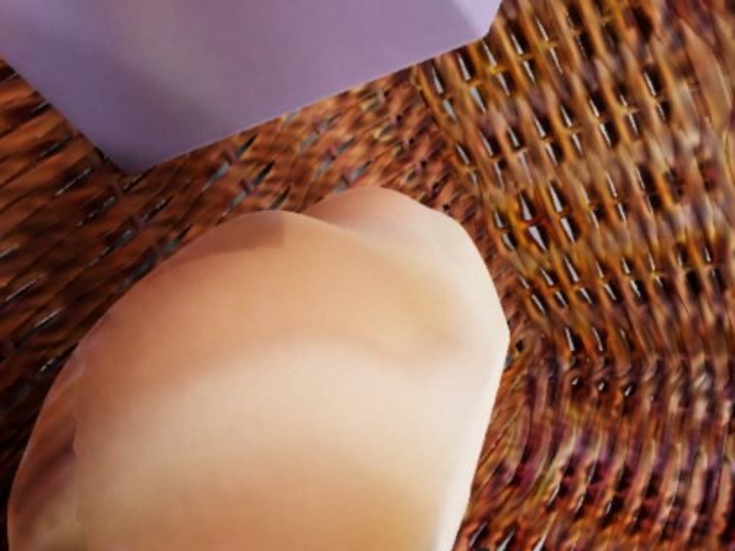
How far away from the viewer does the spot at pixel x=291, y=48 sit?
4 inches

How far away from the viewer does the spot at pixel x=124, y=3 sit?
4 inches

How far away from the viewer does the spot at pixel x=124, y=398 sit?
4 inches

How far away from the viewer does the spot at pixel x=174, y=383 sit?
4 inches

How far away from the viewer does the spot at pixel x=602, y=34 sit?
7 inches

